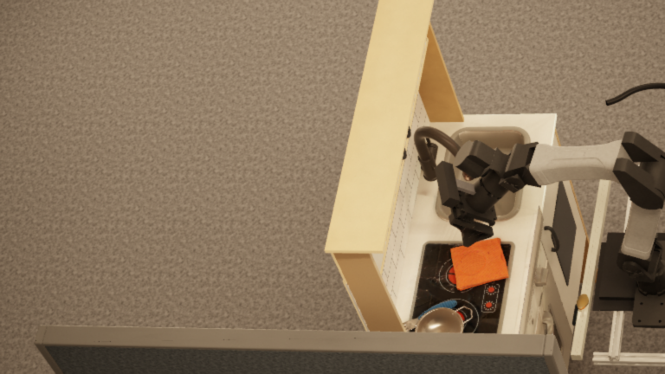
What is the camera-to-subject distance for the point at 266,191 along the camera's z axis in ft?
17.913

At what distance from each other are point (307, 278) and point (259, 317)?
0.155 m

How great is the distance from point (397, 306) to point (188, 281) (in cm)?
111.6

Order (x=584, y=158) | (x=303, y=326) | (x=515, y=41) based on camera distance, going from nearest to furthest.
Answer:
(x=584, y=158) → (x=303, y=326) → (x=515, y=41)

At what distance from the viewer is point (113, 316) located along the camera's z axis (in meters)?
5.354

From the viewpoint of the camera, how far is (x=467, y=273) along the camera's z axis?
171.11 inches

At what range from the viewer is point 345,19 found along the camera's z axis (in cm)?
573.8

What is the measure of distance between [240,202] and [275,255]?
21.0 cm

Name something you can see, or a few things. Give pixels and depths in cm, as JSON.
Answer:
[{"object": "orange cloth", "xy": [486, 256], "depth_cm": 435.8}, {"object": "wok", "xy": [433, 317], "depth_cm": 429.4}]

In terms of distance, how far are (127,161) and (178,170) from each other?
15.8 cm

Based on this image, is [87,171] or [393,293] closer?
[393,293]

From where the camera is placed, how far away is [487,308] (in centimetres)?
429.1

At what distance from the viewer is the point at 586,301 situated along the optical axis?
13.893 feet

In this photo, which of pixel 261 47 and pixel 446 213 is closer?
pixel 446 213

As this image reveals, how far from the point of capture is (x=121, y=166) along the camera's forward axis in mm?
5640

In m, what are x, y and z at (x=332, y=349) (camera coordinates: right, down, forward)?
(0.001, 0.303, 3.962)

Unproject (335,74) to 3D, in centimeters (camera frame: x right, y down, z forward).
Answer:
(0.8, -30.0, 563.2)

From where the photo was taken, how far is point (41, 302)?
544.2 centimetres
